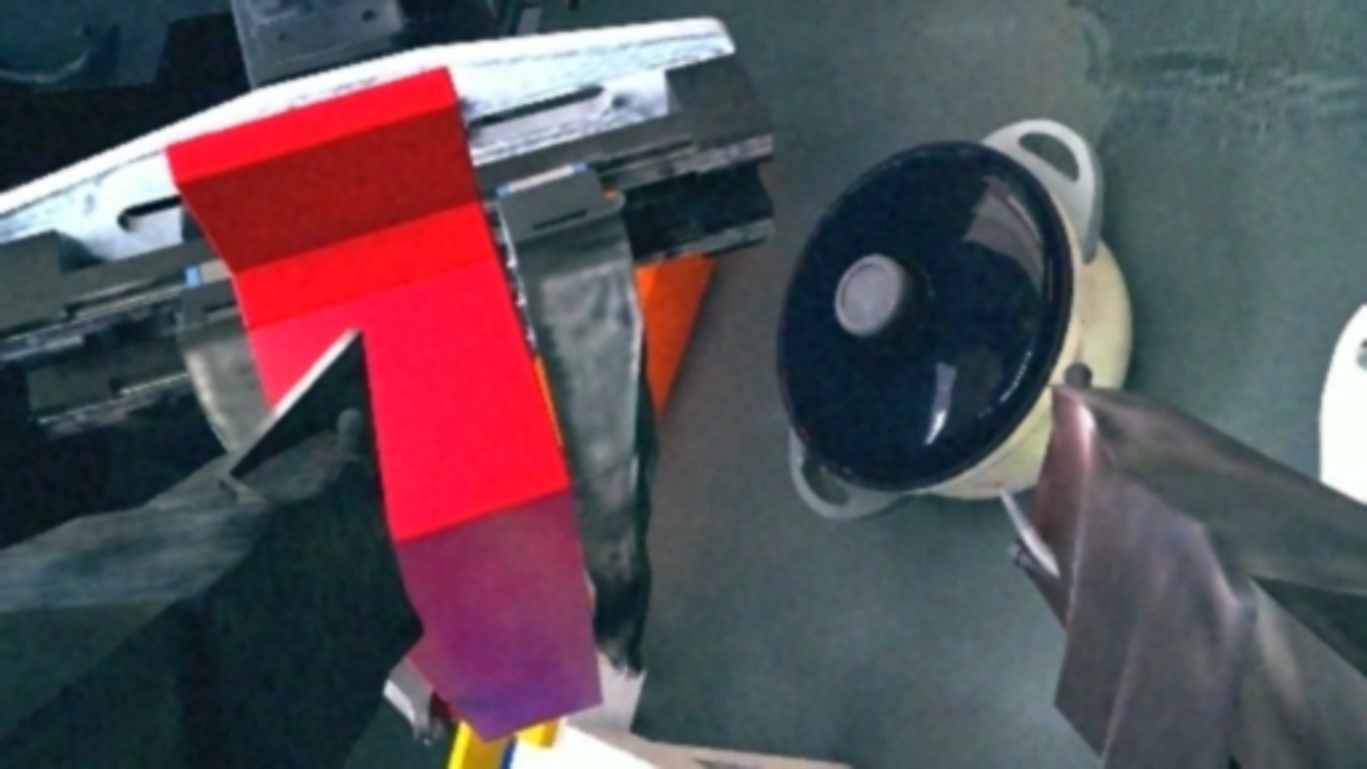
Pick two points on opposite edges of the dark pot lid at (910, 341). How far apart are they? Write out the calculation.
Physical size ≈ 11.8 cm
Opposite edges: (842, 480), (1004, 155)
Apparent size = √((1004 − 842)² + (480 − 155)²) = 363 px
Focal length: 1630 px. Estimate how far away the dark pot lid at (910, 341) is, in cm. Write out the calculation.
Depth = focal length × physical size ÷ apparent size = 1630 × 11.8 ÷ 363 = 53.0 cm
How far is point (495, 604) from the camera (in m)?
0.20
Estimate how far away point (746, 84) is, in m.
0.32
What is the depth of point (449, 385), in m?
0.16
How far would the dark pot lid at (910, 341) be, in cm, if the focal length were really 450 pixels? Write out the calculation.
Depth = focal length × physical size ÷ apparent size = 450 × 11.8 ÷ 363 = 14.6 cm
